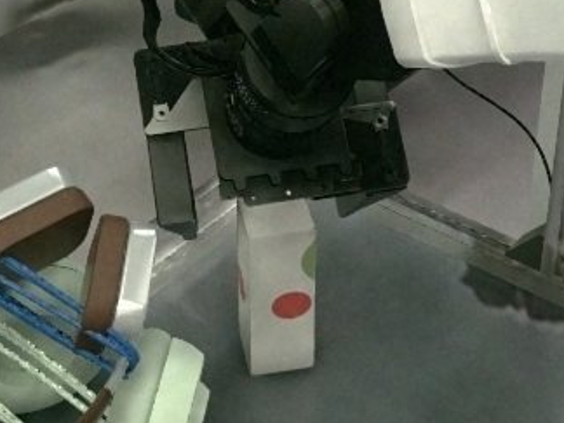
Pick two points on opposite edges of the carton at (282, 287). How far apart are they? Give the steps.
Actual size ≈ 5.3 cm
Edges: (238, 287), (315, 287)
Size in the image = 315 − 238 = 77 px
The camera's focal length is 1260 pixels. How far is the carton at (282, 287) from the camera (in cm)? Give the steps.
Distance from the camera = focal length × actual size / size in the image = 1260 × 5.3 / 77 = 86.7 cm
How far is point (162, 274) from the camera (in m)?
0.945
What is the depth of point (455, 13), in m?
0.503
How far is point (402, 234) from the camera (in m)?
0.972
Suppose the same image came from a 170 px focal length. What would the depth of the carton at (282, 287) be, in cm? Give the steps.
Distance from the camera = focal length × actual size / size in the image = 170 × 5.3 / 77 = 11.7 cm
